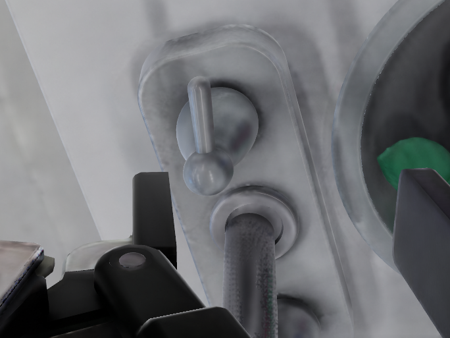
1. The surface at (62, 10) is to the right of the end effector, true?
nope
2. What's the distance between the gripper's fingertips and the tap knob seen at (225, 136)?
roughly 9.8 centimeters
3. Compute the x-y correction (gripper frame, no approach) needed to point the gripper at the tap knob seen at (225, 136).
0.1 centimeters to the left, 1.8 centimeters down
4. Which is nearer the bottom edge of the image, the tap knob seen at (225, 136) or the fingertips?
the fingertips
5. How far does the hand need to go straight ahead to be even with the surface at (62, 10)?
roughly 15.1 centimeters
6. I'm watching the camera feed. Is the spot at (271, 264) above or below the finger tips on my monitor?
below
